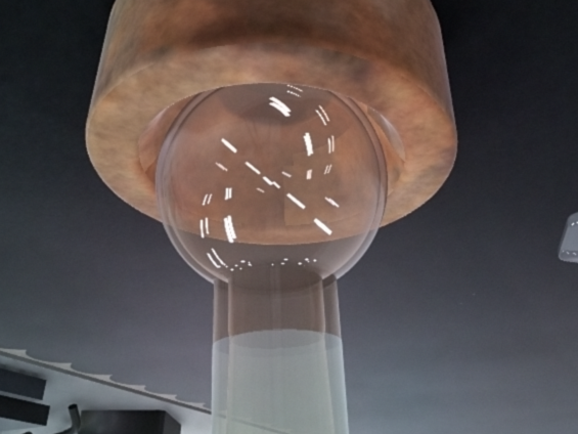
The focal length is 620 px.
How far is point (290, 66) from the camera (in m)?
0.105
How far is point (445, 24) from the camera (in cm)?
14.0
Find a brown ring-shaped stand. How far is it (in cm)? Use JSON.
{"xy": [285, 26], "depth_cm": 10.2}
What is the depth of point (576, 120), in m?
0.171
